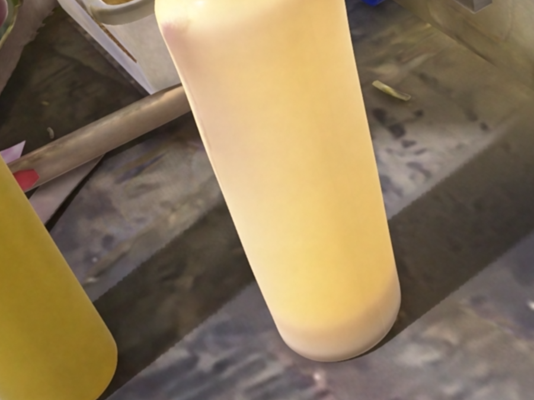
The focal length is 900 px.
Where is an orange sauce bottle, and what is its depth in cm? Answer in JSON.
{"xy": [243, 42], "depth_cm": 30.3}
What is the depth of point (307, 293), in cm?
40.4
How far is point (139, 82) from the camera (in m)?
0.643
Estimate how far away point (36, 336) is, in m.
0.420
